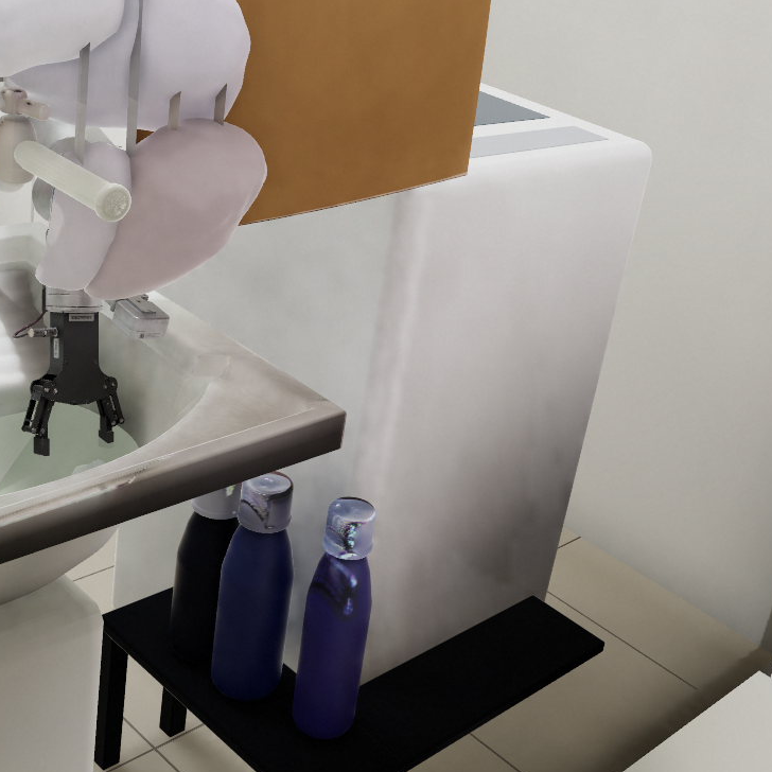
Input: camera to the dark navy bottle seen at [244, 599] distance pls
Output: 64.7 inches.
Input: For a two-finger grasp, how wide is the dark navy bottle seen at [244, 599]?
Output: 3.7 inches.
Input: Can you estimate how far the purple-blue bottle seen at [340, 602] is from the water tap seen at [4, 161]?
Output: 29.9 inches.
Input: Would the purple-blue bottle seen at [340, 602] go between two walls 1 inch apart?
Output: No.
